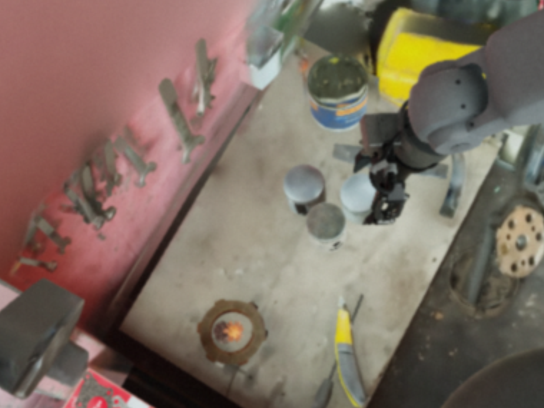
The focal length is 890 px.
### does the spot at pixel 118,395 sit further than 2 feet away from the lens
yes

### What is the depth value of the spot at pixel 368,139? (in feet) Leave out the unit.
3.4

### how far away is the blue grease can at 329,95 from the camera in this shot
(in feet) Leave out the unit.
4.3

